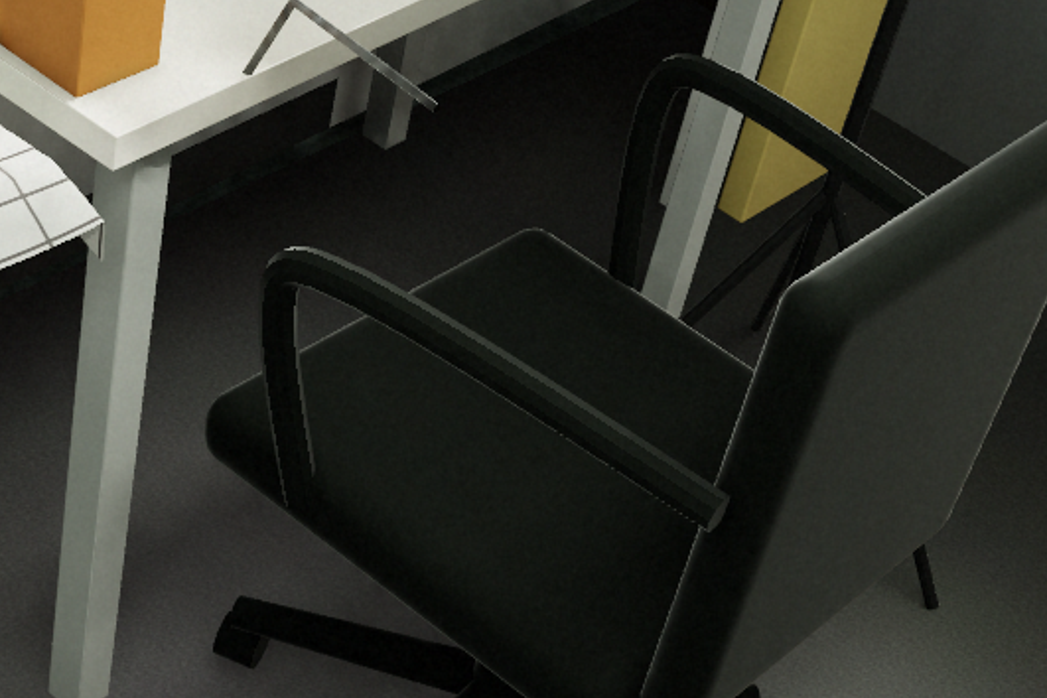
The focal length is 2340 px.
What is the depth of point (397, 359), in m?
2.158
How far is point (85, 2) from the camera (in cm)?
176.6
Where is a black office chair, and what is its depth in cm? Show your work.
Location: (486, 395)
Edges: (258, 314), (865, 590)
Apparent span = √((865 - 258)² + (590 - 314)²) = 667 px
Physical span ≈ 56.7 cm
Depth = focal length · physical span / apparent span = 2340 · 56.7 / 667 = 198.9 cm
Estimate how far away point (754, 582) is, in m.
1.798
